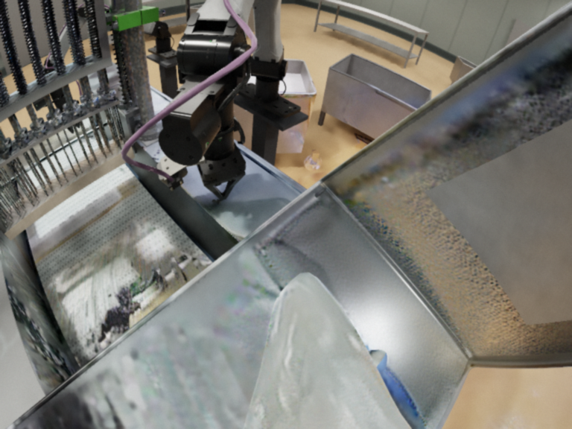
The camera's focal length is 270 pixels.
1. What is the depth value of the ribbed cylinder near (40, 75)?
31.2 centimeters
2. Is the spot at (406, 197) nearer to the camera than the spot at (479, 77), or the other way round?
The spot at (479, 77)
3. What depth does the camera see the spot at (188, 225) at?
61.1 centimeters
4. So how far is the ribbed cylinder near (40, 75) from the spot at (188, 225)?
46.9 centimeters
5. What distance separates the spot at (547, 64) from the spot at (471, 313)?
37.5 centimeters
6. How much distance lies between the spot at (406, 197) and the spot at (163, 403), point to point?
41.1 centimeters
7. What's the distance from my viewpoint to the spot at (49, 109)?
37.1 centimeters
8. which one closer to camera, the spot at (547, 64) or the spot at (471, 313)?
The spot at (547, 64)
